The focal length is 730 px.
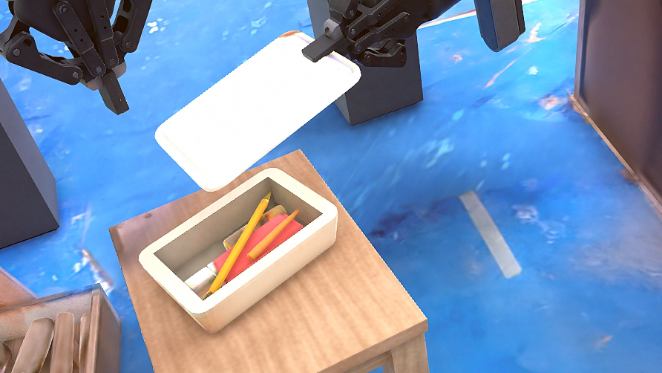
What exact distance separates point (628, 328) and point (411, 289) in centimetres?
25.5

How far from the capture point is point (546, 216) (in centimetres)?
97.5

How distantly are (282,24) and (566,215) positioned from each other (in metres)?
0.773

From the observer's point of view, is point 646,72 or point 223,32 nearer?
point 646,72

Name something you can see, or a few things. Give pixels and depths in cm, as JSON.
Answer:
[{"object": "yellow pencil", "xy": [223, 271], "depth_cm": 66.4}, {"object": "pale curved wooden handle", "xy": [27, 357], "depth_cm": 82.6}]

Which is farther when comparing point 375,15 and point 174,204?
point 174,204

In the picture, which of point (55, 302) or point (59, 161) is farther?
point (59, 161)

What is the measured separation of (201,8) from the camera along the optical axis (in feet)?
5.332

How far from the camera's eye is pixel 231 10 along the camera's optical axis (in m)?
1.592

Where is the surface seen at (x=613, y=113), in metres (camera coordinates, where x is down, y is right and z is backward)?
(-0.103, 0.398, -1.031)

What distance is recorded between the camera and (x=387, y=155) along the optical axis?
44.39 inches

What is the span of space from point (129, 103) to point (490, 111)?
2.182 feet

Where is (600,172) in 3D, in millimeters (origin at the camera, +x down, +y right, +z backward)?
(-20, 377, -1022)

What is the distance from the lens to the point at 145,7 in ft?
1.854

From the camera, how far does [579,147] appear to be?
1.069 metres

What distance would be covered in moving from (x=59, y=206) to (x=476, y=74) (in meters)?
0.725

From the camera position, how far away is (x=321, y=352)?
0.619 metres

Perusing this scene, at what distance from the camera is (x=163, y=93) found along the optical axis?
1376 mm
